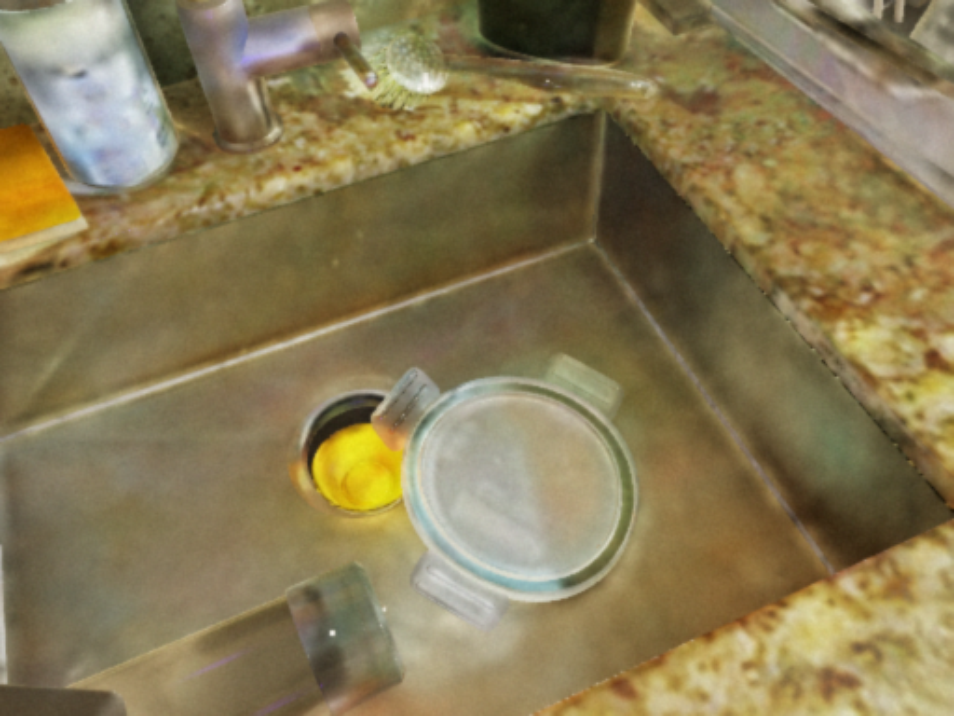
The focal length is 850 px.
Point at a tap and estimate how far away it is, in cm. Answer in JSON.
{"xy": [239, 68], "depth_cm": 56.0}
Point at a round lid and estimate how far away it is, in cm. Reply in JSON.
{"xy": [537, 487], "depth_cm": 57.7}
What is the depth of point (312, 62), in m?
0.577
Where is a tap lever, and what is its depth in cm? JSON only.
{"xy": [353, 60], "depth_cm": 54.8}
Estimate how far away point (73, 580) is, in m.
0.572
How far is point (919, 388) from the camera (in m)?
0.455
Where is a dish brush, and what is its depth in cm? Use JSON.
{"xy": [422, 79], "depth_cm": 61.5}
